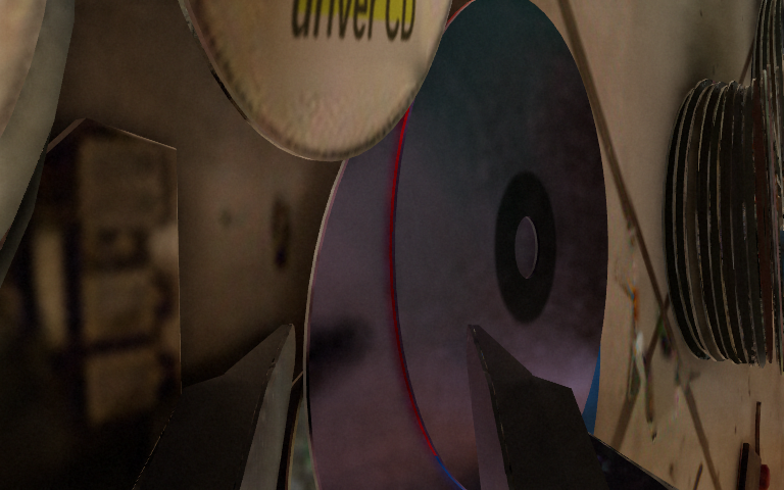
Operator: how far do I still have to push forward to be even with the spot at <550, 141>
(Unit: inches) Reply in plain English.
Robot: The along-axis distance from the fingertips to the spot at <550, 141> works out to 2.9in.
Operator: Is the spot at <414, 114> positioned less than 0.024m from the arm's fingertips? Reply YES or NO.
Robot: NO.
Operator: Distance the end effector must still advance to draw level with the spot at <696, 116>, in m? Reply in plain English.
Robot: The spot at <696, 116> lies ahead of the gripper tips, along the gripper axis, by 0.192m.
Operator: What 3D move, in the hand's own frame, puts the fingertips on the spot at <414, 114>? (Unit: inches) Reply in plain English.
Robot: In the end effector's own frame, reaching the spot at <414, 114> takes a move of 0.3in to the right, 1.5in up and 0.8in forward.
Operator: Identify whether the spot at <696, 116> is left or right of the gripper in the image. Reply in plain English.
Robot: Relative to the gripper, the spot at <696, 116> is on the right.
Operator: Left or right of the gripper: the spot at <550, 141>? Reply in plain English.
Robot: To line up with the spot at <550, 141>, the gripper must shift right.
